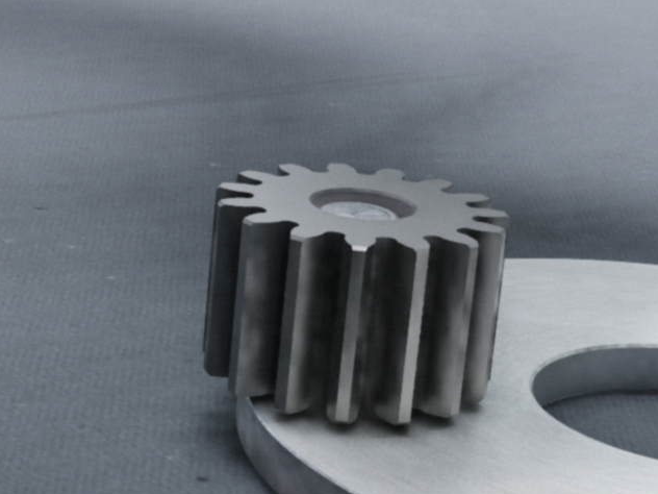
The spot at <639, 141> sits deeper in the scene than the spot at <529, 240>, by 8.3 cm.
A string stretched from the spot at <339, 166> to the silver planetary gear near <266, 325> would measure 3.7 cm.
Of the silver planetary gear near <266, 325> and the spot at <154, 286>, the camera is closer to the silver planetary gear near <266, 325>.
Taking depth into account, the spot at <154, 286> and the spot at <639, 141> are 16.7 cm apart.
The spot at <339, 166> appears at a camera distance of 35.8 cm.
